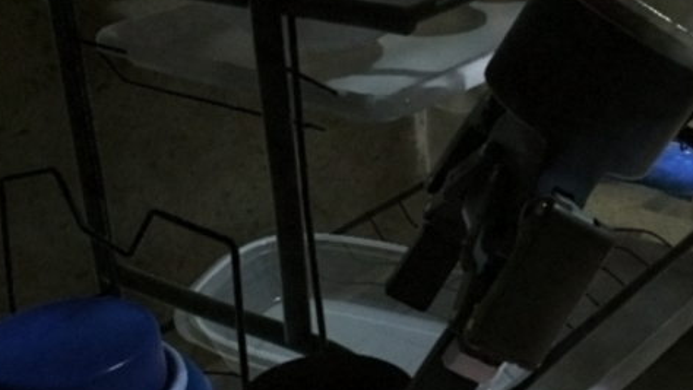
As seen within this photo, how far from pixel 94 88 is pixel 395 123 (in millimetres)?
319

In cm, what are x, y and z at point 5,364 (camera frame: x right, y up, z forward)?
(-10.6, -5.3, 36.9)

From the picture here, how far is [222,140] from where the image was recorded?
855 mm

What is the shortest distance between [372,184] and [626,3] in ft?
2.01

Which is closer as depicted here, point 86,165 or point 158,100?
point 86,165

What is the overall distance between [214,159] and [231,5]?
292 millimetres

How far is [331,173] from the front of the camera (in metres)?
0.95

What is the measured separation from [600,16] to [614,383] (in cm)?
39.1

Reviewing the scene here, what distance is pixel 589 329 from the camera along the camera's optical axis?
2.423 feet

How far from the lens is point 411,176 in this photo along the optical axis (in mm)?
1041

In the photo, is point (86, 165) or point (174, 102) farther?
point (174, 102)

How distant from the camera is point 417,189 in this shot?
3.193 ft

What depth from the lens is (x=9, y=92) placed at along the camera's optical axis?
0.71m

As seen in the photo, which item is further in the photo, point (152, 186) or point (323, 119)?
point (323, 119)

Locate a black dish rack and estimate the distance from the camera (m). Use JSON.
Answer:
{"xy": [287, 199], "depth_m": 0.590}

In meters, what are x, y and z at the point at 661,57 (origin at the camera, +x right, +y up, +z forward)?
(0.110, 0.048, 0.403)

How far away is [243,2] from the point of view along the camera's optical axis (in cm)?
56.4

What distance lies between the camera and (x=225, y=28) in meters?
0.75
